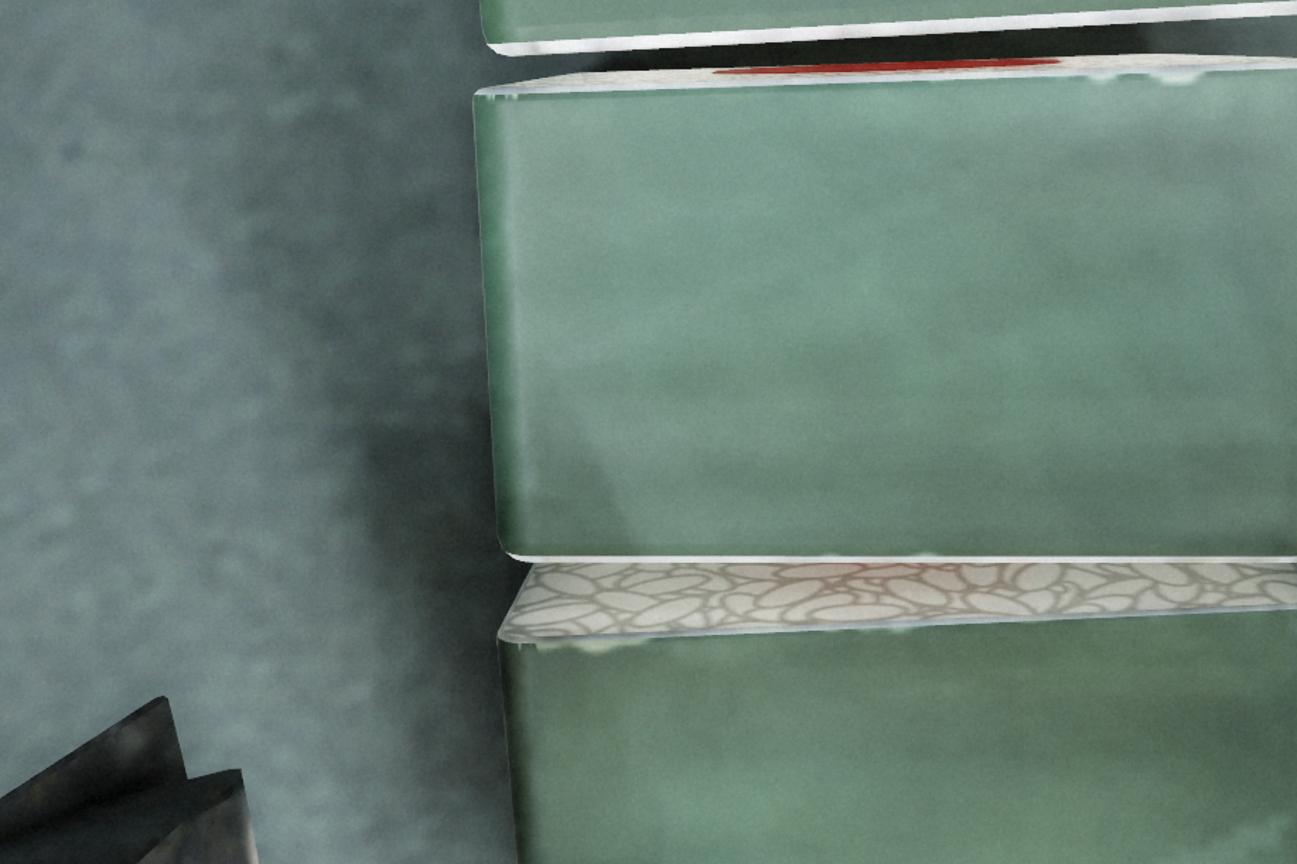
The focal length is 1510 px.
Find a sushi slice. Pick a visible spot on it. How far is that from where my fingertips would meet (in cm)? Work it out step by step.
Where the fingertips would meet: at (912, 785), depth ≈ 7.9 cm
Sushi slice: at (915, 297), depth ≈ 6.3 cm
Ahead = object depth − fingertip depth = 6.3 − 7.9 = -1.6 cm
Right of the fingertips ≈ -0.1 cm
Down from the fingertips ≈ -2.4 cm
Straight-line distance = √(ahead² + right² + down²) = √((-1.6)² + (-0.1)² + (-2.4)²) = 2.9 cm
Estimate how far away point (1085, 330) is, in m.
0.063
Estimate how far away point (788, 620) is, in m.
0.067
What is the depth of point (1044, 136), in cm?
6.2
